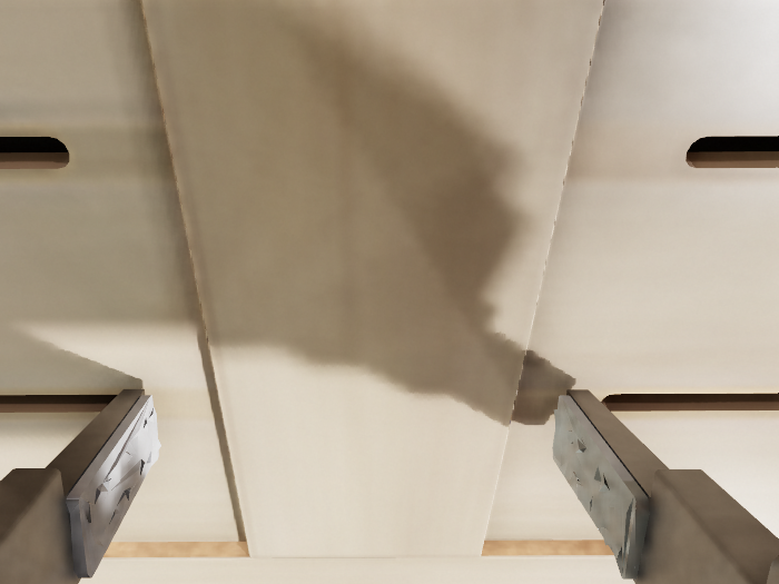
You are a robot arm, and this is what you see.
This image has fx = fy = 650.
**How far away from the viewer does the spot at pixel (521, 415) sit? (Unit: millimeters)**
roughly 144 mm

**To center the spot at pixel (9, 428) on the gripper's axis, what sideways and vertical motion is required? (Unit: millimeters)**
left: 78 mm; down: 5 mm

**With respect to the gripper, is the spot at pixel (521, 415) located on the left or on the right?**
right

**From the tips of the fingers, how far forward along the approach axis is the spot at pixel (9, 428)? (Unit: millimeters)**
roughly 9 mm

